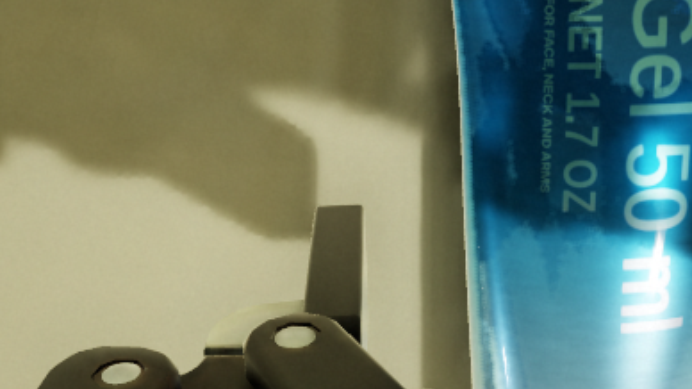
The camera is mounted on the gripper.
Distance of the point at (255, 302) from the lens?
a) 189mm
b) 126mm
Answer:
a
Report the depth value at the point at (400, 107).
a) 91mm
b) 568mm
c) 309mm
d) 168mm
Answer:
d
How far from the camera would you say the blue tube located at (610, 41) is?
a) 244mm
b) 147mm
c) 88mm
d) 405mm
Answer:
b
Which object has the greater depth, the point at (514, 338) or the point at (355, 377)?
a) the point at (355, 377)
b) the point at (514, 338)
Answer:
b
